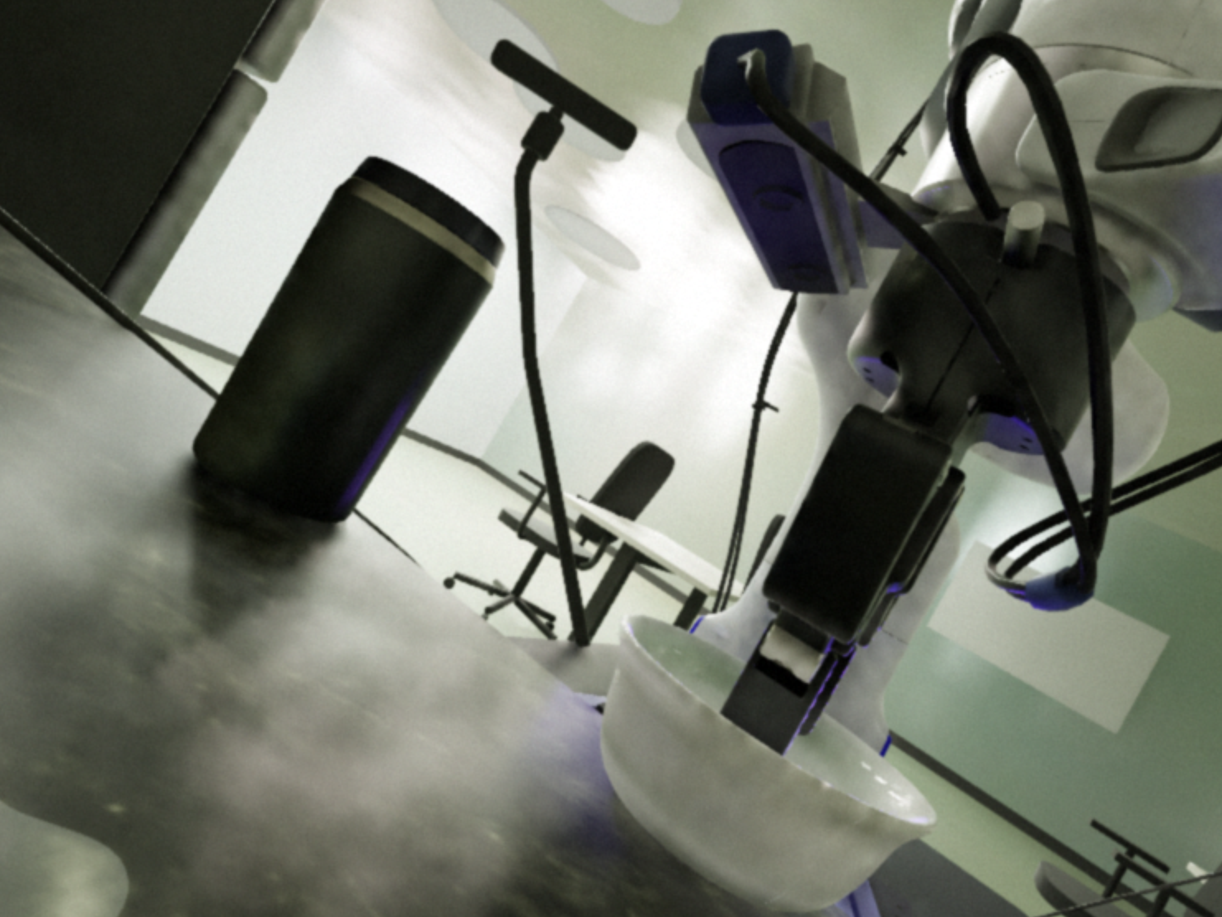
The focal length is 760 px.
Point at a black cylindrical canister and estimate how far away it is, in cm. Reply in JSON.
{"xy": [391, 337], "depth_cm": 34.1}
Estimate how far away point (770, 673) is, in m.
0.232
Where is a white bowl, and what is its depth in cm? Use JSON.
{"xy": [678, 686], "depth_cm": 21.6}
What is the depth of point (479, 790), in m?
0.206
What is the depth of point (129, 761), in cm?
14.5
